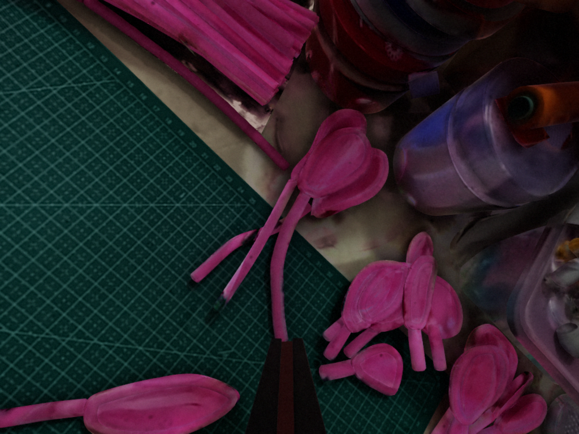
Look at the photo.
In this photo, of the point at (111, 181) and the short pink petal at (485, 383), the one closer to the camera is the point at (111, 181).
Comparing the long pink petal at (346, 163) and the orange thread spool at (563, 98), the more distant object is the long pink petal.
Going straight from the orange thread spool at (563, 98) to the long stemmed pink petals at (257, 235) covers 179 millimetres.
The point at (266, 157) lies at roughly 243 millimetres from the camera.
